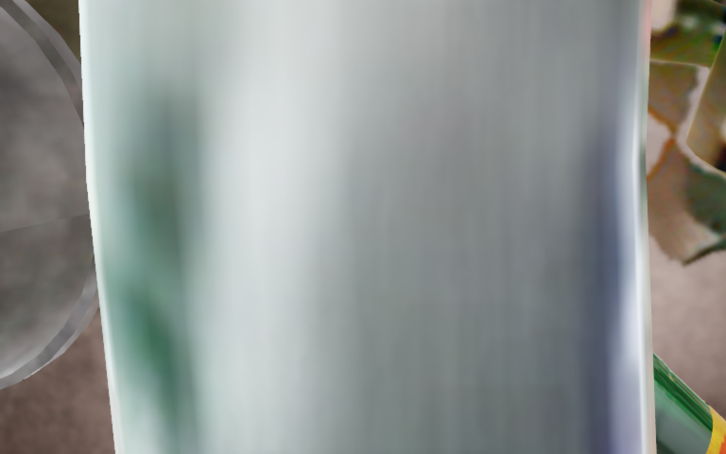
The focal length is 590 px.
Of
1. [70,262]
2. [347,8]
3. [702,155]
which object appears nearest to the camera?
[347,8]

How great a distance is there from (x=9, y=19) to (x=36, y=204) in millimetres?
96

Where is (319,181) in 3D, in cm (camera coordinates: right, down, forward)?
(-0.3, -0.3, 4.5)

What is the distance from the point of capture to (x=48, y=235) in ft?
0.86

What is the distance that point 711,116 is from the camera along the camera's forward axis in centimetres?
21.2

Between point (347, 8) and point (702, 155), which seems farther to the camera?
point (702, 155)

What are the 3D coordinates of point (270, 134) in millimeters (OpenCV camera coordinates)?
(-7, -7, 45)

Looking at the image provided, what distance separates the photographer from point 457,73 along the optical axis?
1.75 inches

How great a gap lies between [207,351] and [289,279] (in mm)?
10

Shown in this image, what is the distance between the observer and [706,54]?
0.23 m

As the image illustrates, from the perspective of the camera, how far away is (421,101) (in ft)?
0.14

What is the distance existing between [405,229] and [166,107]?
0.02 meters

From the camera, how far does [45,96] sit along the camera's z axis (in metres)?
0.27

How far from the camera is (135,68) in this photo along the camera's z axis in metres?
0.05

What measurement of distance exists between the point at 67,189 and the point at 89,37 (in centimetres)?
24.2

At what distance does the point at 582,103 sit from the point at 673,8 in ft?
0.67

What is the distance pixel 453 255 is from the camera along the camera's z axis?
4.6 cm

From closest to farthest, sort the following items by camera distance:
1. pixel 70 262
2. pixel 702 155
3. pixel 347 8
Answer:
1. pixel 347 8
2. pixel 702 155
3. pixel 70 262

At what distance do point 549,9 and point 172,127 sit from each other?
0.03 metres

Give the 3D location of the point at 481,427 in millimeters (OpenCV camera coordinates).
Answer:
(10, 16, 48)

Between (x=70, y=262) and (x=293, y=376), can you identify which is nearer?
(x=293, y=376)

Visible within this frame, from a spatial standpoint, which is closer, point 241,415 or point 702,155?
point 241,415

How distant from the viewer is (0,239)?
23.6cm
